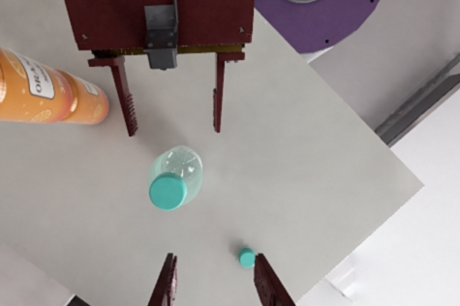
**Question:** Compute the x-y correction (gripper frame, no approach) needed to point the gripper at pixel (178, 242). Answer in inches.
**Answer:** left: 2.0in and down: 4.3in

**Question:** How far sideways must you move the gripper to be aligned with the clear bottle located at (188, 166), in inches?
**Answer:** left: 0.9in

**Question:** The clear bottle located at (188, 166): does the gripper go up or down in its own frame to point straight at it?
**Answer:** up

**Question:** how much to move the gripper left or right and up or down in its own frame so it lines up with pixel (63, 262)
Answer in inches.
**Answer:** left: 10.9in and down: 6.0in

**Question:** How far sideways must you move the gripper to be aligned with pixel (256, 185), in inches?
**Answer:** right: 3.5in

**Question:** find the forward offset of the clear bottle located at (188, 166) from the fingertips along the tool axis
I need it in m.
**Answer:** about 0.094m

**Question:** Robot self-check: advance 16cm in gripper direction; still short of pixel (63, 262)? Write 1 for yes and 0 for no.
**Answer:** 1

